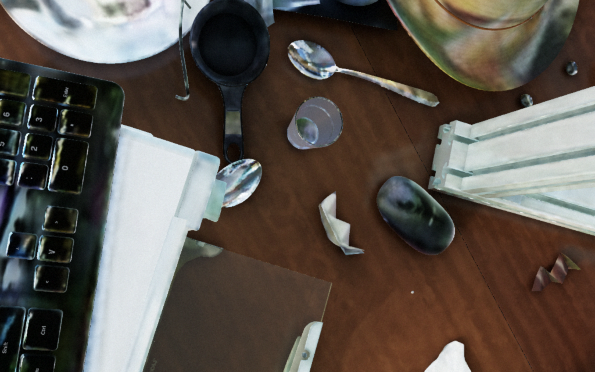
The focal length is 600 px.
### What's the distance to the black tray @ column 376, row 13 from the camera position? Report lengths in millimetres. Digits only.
689

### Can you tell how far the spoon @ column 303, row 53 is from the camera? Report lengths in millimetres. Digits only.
672

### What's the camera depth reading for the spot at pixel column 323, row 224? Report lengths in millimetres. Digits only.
664

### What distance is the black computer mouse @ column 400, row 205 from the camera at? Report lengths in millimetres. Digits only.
661

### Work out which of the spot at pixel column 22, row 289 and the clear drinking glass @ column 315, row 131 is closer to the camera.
spot at pixel column 22, row 289

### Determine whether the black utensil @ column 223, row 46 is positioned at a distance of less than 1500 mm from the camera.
Yes

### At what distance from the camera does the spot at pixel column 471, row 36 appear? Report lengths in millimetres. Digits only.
686

